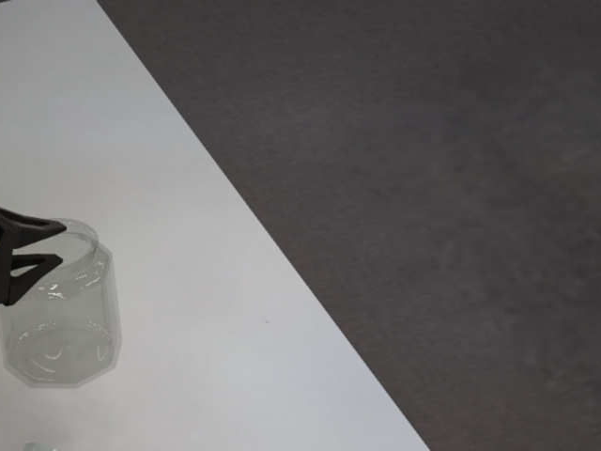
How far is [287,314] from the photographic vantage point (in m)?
1.889

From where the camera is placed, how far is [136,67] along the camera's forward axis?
7.765 feet

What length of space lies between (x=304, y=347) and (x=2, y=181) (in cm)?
49.8

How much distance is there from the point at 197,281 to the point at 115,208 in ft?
0.608

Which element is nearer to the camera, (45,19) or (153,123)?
(153,123)

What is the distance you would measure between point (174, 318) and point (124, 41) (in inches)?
25.51

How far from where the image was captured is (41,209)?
208.4cm

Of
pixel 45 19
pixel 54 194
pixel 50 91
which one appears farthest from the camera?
pixel 45 19

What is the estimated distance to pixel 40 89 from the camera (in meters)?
2.326

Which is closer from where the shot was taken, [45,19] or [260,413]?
[260,413]

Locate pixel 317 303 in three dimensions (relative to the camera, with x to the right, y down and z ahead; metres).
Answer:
(0.018, 0.082, 1.903)

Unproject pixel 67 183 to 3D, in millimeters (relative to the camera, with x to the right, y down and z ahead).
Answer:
(-275, -49, 2129)

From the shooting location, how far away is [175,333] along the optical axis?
6.135 ft

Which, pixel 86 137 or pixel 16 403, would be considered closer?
pixel 16 403

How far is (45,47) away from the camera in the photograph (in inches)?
95.50

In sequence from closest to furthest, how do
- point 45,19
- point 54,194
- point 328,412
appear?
1. point 328,412
2. point 54,194
3. point 45,19

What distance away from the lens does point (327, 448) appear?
5.592 feet

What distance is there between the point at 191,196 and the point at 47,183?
0.177 m

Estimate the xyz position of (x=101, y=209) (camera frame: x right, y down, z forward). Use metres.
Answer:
(-0.228, -0.018, 2.077)

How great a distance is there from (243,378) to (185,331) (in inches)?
4.08

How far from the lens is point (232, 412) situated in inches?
69.13

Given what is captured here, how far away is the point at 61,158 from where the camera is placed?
7.148 feet

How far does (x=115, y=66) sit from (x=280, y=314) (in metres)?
0.611
